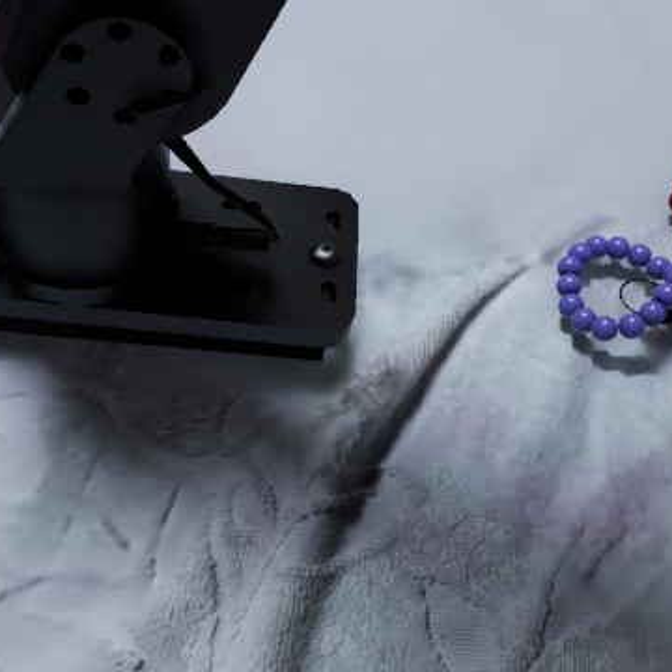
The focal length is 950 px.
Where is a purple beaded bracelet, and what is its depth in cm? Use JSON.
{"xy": [671, 294], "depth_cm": 35.6}
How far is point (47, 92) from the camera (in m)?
0.243
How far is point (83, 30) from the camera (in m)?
0.230
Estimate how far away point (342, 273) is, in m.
0.347
